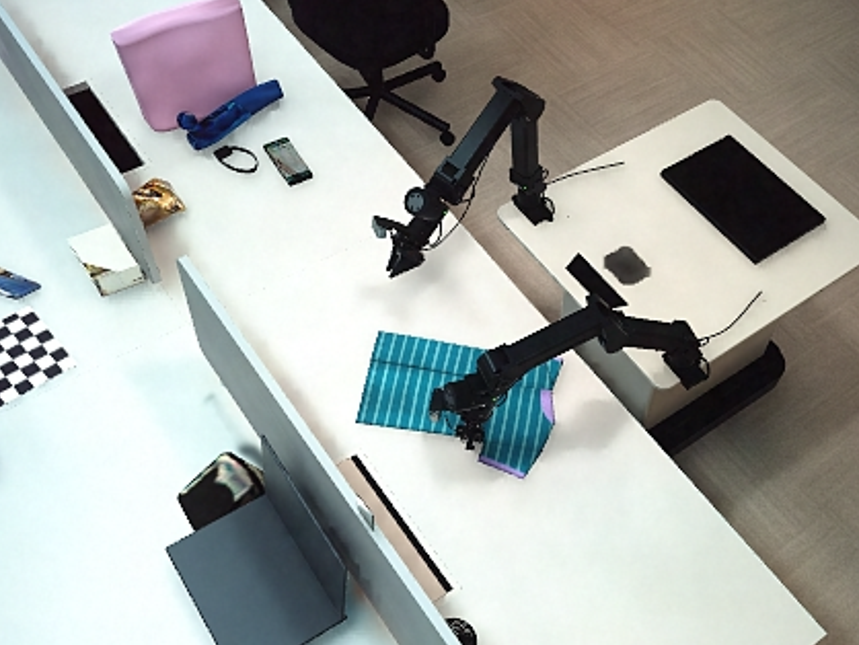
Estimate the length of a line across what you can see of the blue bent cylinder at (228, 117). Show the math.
Real size ~ 28.1 cm
Endpoints: (189, 131), (283, 98)
Size in the image = sqrt((283 - 189)**2 + (131 - 98)**2) = 100 px
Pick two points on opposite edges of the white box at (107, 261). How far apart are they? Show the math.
Real size ~ 16.5 cm
Endpoints: (88, 231), (125, 289)
Size in the image = sqrt((125 - 88)**2 + (289 - 231)**2) = 69 px
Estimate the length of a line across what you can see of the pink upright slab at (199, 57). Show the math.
Real size ~ 31.8 cm
Endpoints: (129, 83), (248, 39)
Size in the image = sqrt((248 - 129)**2 + (83 - 39)**2) = 127 px
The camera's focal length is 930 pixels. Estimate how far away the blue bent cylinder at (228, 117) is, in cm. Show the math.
Distance = focal length * real size / size in the image = 930 * 28.1 / 100 = 261.3 cm
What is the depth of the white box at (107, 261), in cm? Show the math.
Distance = focal length * real size / size in the image = 930 * 16.5 / 69 = 222.4 cm
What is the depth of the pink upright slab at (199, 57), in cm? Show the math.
Distance = focal length * real size / size in the image = 930 * 31.8 / 127 = 232.9 cm
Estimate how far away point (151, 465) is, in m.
1.947
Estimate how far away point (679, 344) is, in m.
2.054
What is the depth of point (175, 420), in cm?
200.8
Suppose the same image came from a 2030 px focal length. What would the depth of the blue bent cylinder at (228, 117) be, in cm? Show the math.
Distance = focal length * real size / size in the image = 2030 * 28.1 / 100 = 570.4 cm
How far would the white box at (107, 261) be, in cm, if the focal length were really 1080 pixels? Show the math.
Distance = focal length * real size / size in the image = 1080 * 16.5 / 69 = 258.3 cm
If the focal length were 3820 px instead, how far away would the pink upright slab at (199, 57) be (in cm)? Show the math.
Distance = focal length * real size / size in the image = 3820 * 31.8 / 127 = 956.5 cm
